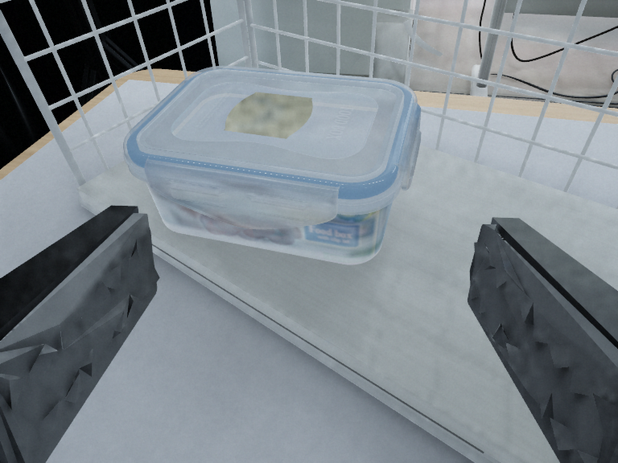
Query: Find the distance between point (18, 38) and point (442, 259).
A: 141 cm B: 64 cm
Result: A: 141 cm
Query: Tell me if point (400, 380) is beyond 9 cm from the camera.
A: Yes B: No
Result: A: Yes
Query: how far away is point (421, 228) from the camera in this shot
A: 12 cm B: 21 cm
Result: B: 21 cm
